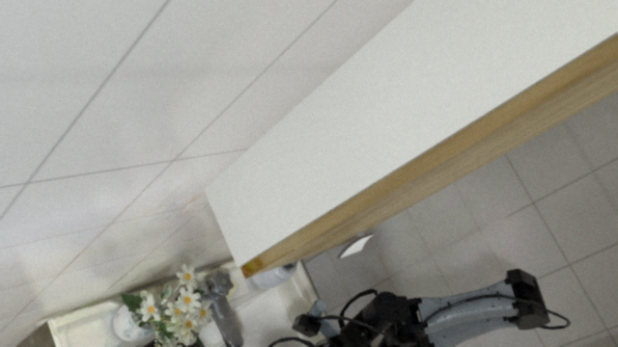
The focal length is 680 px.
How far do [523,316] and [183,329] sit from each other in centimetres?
62.1

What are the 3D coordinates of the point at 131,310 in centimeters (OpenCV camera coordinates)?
(-28.2, 21.9, 108.7)

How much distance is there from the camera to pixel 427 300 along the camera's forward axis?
1310mm

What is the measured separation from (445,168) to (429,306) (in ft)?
2.212

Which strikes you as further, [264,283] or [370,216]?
[264,283]

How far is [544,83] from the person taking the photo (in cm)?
56.3

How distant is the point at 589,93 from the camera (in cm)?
64.0

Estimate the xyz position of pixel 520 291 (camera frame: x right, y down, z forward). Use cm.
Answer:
(41.6, 23.2, 133.8)

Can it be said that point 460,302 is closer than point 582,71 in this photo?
No

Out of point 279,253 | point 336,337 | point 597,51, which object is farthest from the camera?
point 336,337

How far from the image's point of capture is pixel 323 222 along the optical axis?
0.748 m

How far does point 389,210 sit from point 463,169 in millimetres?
113

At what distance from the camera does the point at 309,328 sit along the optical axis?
48.83 inches

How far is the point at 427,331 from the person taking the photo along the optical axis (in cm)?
130.3

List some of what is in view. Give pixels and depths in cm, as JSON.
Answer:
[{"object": "wooden panel", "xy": [447, 164], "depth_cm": 66.8}, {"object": "chrome tap knob", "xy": [217, 285], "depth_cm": 125.6}, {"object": "daisy bouquet", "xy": [182, 308], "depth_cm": 109.0}]

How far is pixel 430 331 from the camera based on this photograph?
130.6 cm

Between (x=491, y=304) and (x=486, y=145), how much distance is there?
70.3cm

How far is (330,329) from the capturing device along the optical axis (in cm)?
125.4
